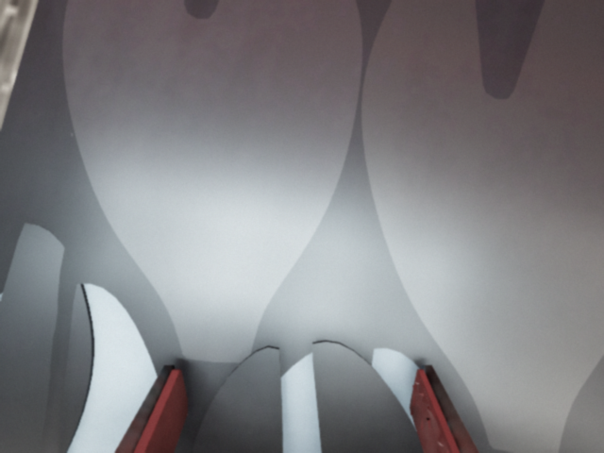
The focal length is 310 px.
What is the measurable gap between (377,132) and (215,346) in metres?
0.10

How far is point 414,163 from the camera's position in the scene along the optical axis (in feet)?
0.40

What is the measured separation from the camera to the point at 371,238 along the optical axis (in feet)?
0.40

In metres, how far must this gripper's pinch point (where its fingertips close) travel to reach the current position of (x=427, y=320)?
0.06

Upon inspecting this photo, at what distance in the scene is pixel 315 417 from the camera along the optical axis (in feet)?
0.40

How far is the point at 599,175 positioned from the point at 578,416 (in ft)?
0.30

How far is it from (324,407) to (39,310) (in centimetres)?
11.5

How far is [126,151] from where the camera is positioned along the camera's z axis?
0.12 metres

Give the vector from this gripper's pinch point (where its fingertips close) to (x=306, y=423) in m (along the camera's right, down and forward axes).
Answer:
(0.003, 0.015, 0.004)

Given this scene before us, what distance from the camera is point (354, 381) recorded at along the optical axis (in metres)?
0.12

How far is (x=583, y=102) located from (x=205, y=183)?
0.499 feet

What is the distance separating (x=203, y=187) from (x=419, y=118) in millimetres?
89

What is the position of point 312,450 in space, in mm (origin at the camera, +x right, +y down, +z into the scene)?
(4, 86, 120)

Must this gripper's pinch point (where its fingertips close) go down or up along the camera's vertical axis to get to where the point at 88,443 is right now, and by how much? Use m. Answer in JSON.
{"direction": "down", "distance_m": 0.023}

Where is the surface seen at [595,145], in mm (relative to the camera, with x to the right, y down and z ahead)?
(115, -32, 121)

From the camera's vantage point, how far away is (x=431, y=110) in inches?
4.82

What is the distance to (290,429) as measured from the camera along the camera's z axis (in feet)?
0.39

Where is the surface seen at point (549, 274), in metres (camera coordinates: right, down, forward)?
(0.095, 0.018, 0.120)

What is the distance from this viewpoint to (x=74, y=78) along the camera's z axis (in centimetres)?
12.3

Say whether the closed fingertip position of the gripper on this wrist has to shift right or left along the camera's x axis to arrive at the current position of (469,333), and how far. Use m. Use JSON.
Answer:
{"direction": "right", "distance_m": 0.066}

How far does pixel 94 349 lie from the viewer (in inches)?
4.79
